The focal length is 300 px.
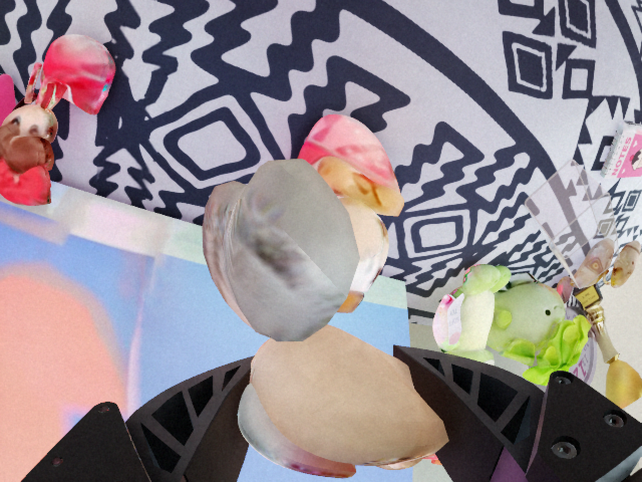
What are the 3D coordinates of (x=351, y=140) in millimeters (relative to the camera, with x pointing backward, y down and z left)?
(-203, -71, -22)

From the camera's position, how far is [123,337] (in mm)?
198

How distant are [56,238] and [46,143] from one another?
0.11 meters

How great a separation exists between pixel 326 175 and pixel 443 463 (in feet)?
0.51

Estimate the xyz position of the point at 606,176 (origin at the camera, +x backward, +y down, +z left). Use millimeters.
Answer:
(-263, -86, -378)

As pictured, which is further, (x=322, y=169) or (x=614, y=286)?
(x=614, y=286)

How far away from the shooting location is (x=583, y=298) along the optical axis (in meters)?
0.51

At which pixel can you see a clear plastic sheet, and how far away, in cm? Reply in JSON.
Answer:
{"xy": [563, 222], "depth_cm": 24.7}

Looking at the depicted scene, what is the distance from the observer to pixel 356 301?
0.20 meters

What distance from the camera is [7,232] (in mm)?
165

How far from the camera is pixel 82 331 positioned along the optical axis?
18.0 cm

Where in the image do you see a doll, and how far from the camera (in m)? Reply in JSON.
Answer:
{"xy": [79, 68], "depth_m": 0.131}

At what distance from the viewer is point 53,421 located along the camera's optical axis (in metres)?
0.14

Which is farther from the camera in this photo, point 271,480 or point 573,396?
point 271,480

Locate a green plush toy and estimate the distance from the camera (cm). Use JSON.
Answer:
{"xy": [460, 328], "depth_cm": 35.1}

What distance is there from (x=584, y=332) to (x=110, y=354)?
592 mm

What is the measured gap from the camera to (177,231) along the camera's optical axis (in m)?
0.26

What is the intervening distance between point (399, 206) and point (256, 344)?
0.17 meters

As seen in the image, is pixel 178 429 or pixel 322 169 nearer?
pixel 178 429

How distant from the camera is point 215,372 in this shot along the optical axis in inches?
3.39
